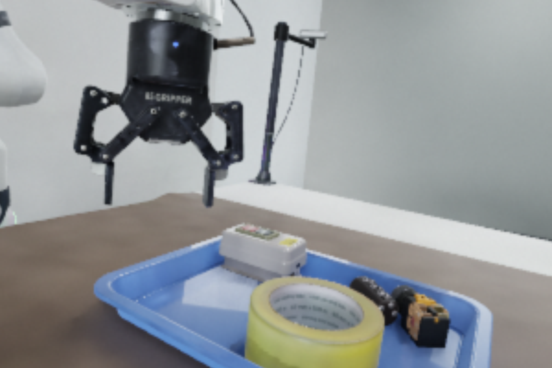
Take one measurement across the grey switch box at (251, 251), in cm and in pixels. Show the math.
Physical span ≈ 10.8 cm
Opposite edges: (221, 244), (303, 264)
Span in the image = √((303 - 221)² + (264 - 244)²) = 84 px
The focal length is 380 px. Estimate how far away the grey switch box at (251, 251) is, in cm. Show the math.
Distance from the camera = focal length · physical span / span in the image = 380 · 10.8 / 84 = 48.9 cm
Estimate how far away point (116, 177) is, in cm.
149.4
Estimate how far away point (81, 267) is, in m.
0.473
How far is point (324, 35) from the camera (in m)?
1.214
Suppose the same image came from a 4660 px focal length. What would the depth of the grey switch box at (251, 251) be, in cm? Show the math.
Distance from the camera = focal length · physical span / span in the image = 4660 · 10.8 / 84 = 599.1 cm
